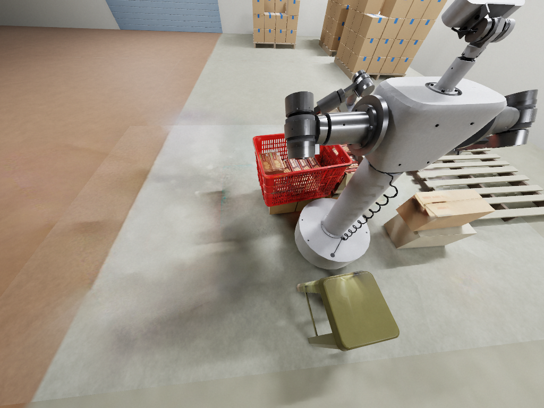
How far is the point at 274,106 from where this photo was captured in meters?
2.715

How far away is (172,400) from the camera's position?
2.786 ft

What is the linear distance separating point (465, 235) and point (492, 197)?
37.80 inches

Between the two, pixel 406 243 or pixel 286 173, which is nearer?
pixel 286 173

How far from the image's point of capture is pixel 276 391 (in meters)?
0.880

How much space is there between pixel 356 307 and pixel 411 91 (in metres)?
0.823

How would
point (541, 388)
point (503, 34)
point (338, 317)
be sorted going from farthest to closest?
point (541, 388) → point (338, 317) → point (503, 34)

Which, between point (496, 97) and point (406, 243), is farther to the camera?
point (406, 243)

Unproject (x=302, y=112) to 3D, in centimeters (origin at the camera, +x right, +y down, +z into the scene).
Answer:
(8.6, -25.5, 44.6)

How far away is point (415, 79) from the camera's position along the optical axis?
1.576 feet

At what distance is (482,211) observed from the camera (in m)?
1.030

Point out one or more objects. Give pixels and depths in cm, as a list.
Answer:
- wooden pallet (498, 202): 156.7 cm
- stool (350, 297): 73.9 cm
- red plastic crate (330, 179): 116.9 cm
- biscuit pack (277, 159): 125.8 cm
- cardboard carton (435, 236): 116.3 cm

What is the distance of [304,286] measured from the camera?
1.005 m

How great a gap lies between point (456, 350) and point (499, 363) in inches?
9.47

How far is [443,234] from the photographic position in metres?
1.169

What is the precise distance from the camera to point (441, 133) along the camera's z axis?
0.452 meters

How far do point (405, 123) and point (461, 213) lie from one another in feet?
3.528

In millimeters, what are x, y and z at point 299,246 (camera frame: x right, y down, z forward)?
(212, 327, 1233)
